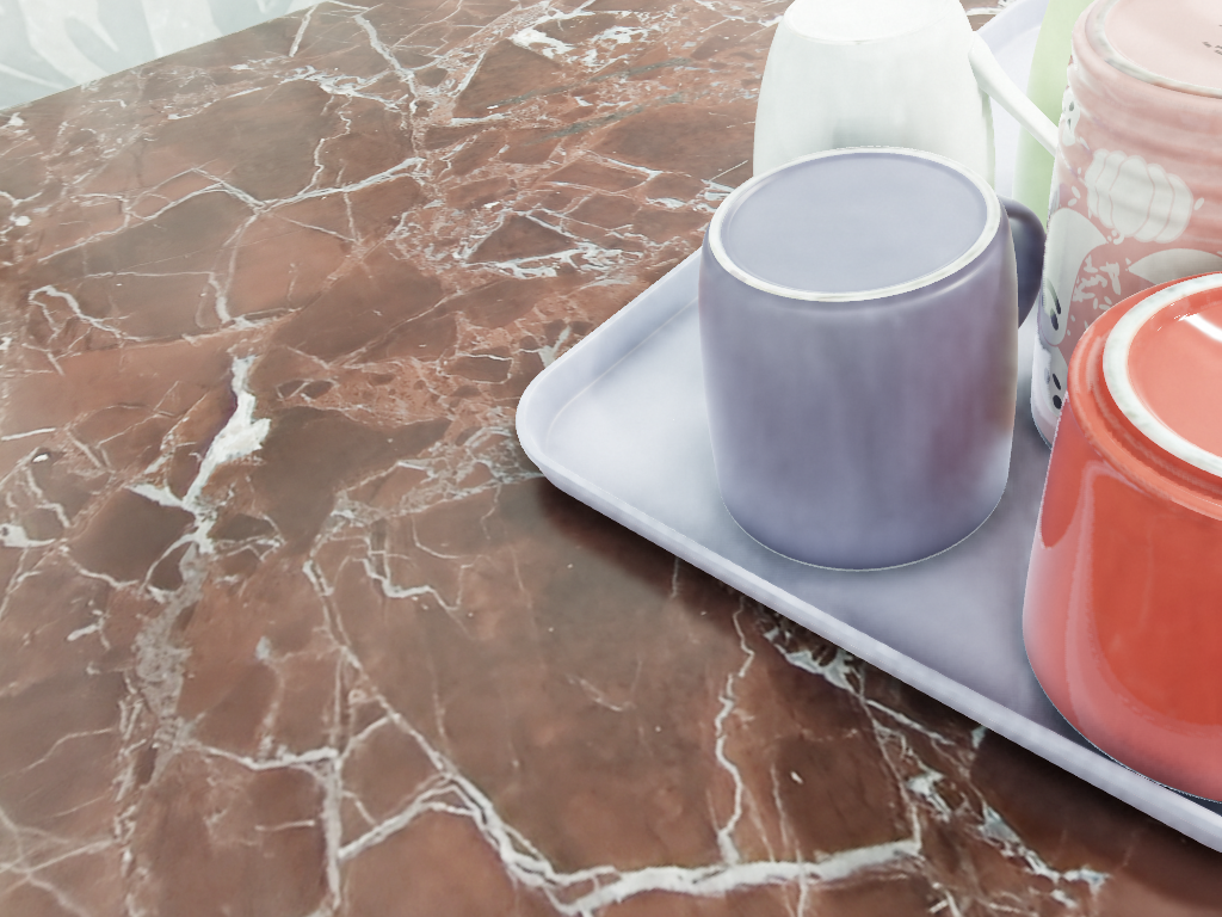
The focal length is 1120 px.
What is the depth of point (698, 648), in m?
0.31
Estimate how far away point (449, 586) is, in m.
0.34
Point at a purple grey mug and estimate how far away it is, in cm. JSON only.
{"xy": [825, 365], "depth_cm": 26.9}
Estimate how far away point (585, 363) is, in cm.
39.1
